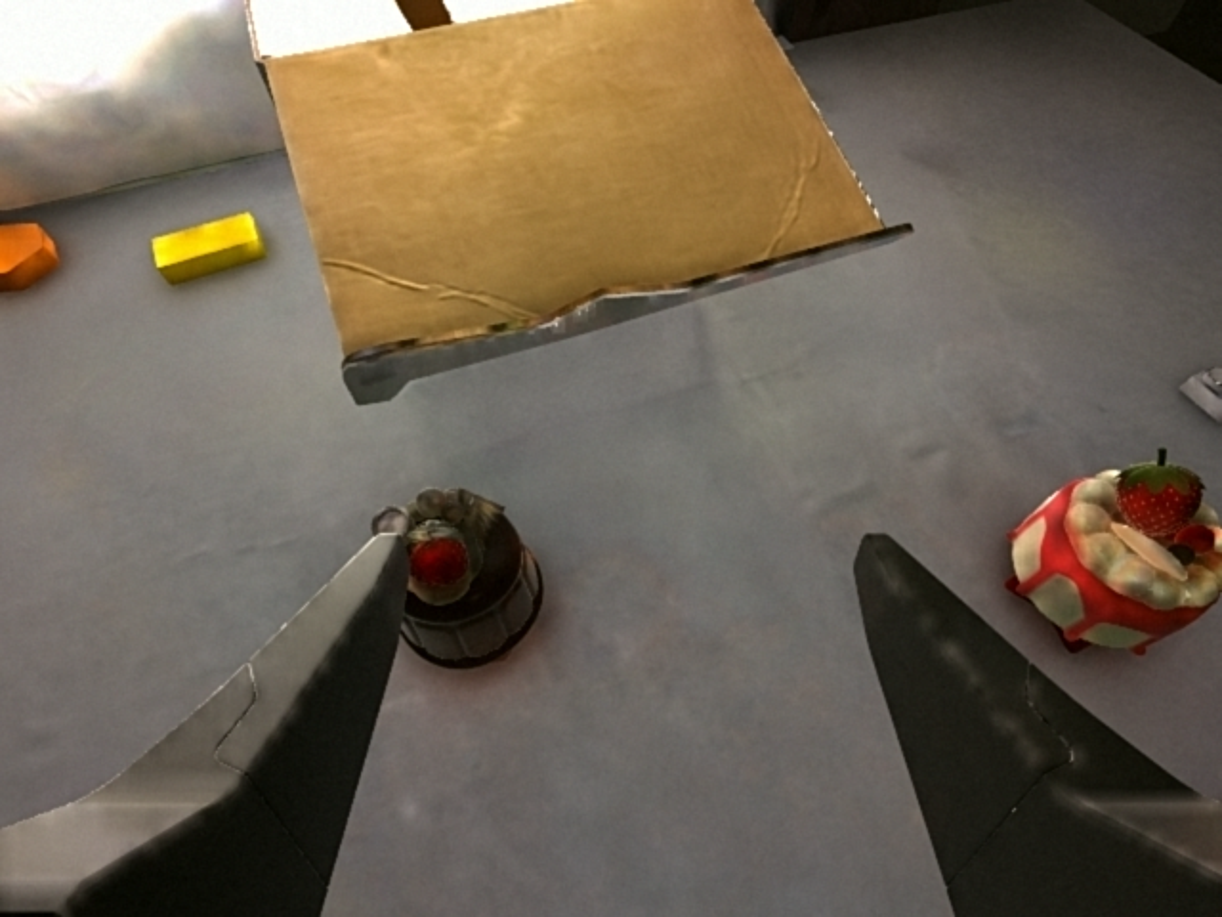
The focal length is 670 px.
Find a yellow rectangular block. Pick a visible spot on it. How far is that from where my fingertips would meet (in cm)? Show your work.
Where the fingertips would meet: at (632, 552), depth: about 13.0 cm
Yellow rectangular block: at (230, 253), depth: about 41.3 cm
Forward = object depth - fingertip depth = 41.3 - 13.0 = 28.3 cm
Right of the fingertips: about -23.8 cm
Down from the fingertips: about -14.4 cm
Distance = sqrt(forward^2 + right^2 + down^2) = sqrt(28.3^2 + (-23.8)^2 + (-14.4)^2) = 39.7 cm
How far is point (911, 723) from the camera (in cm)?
11.1
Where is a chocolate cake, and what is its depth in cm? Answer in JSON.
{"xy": [478, 566], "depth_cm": 23.6}
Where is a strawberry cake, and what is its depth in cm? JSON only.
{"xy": [1114, 551], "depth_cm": 24.4}
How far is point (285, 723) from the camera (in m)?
0.089
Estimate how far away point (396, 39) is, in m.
0.237
